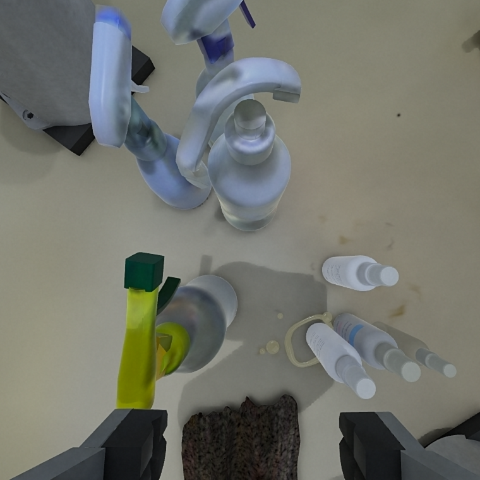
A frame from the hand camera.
Fingertips to the translucent spray bottle at (234, 189), what's the distance?

15.0 centimetres from the fingertips.

Fingertips to the spot at (345, 330), what's the distance?

24.0 centimetres from the fingertips.

Fingertips to the spot at (60, 71), what's the distance?

37.3 centimetres from the fingertips.

Fingertips to the spot at (206, 280), what's the distance?

22.3 centimetres from the fingertips.

